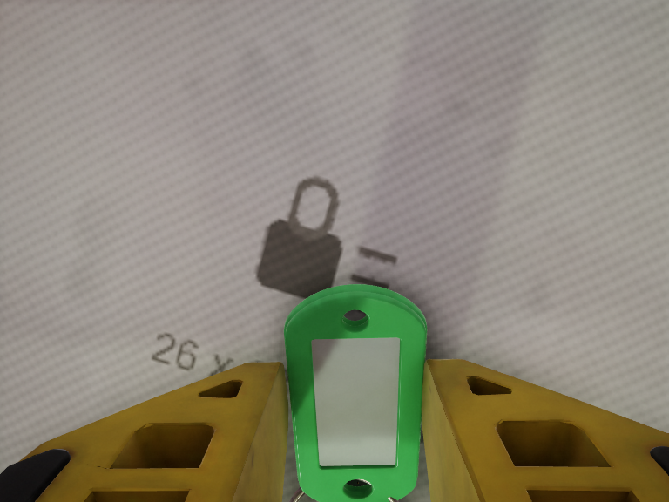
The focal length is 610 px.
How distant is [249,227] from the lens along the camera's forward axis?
112 millimetres

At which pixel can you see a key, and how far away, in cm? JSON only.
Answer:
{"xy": [335, 425], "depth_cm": 10.2}

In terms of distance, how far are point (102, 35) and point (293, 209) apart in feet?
0.154

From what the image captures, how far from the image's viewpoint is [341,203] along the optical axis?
4.32 inches

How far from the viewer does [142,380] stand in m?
0.116

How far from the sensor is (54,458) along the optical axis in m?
0.066

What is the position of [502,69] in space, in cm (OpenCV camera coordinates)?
(2.9, -3.2, 10.5)

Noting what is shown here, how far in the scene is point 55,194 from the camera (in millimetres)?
114

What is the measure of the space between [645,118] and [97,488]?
0.100 metres

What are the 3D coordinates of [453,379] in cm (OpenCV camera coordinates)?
(1.6, 1.8, 8.4)

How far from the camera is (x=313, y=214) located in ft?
0.362

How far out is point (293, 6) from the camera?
0.107 metres

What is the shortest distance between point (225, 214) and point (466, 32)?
54 millimetres

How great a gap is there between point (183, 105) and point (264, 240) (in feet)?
0.094

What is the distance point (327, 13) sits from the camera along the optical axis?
10.7 centimetres
